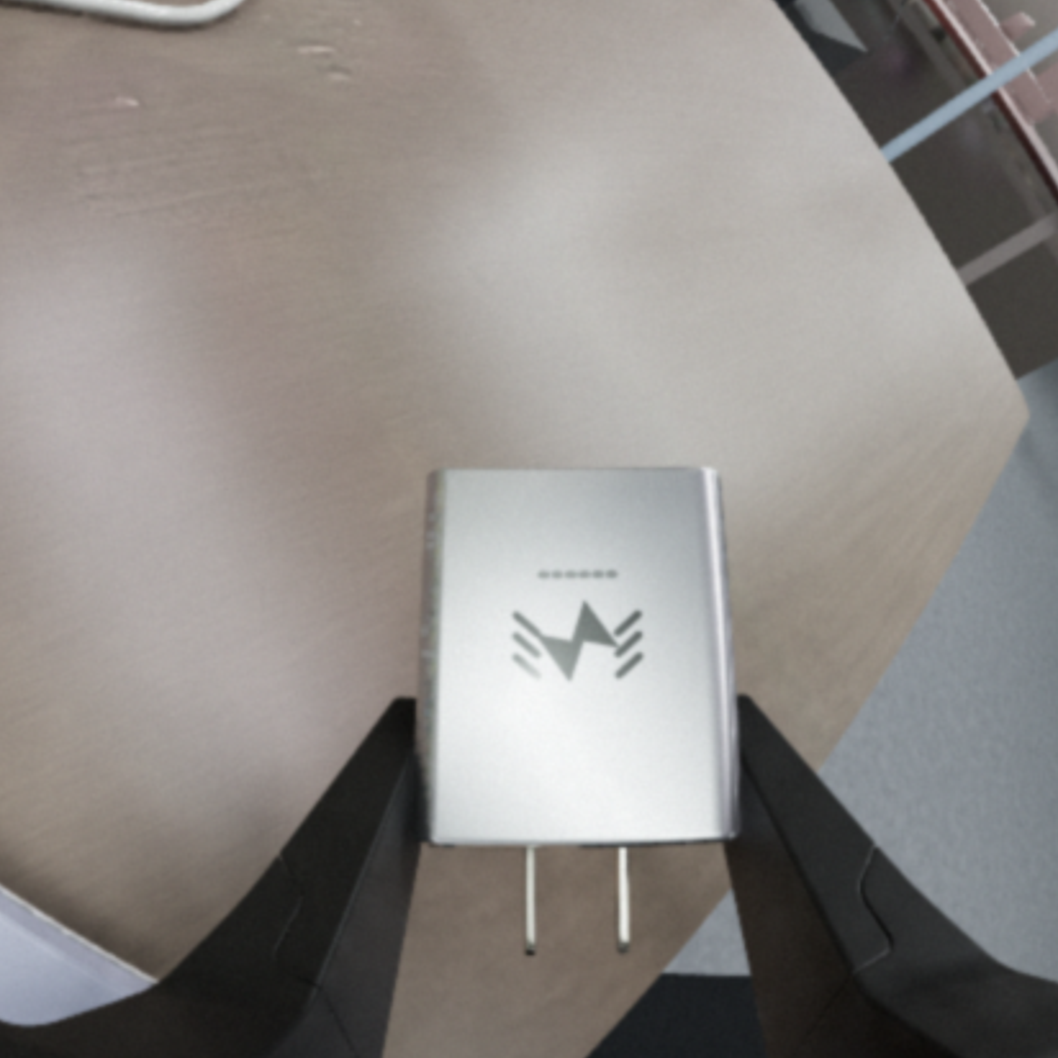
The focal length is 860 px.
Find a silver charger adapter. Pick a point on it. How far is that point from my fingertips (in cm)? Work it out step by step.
Where the fingertips would meet: pixel (558, 722), depth ~ 12.1 cm
Silver charger adapter: pixel (607, 679), depth ~ 10.7 cm
Forward = object depth - fingertip depth = 10.7 - 12.1 = -1.4 cm
Right of the fingertips ~ 0.6 cm
Down from the fingertips ~ -1.1 cm
Straight-line distance = sqrt(forward**2 + right**2 + down**2) = sqrt((-1.4)**2 + 0.6**2 + (-1.1)**2) = 1.9 cm
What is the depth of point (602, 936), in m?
0.21
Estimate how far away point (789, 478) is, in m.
0.37
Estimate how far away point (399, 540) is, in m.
0.23
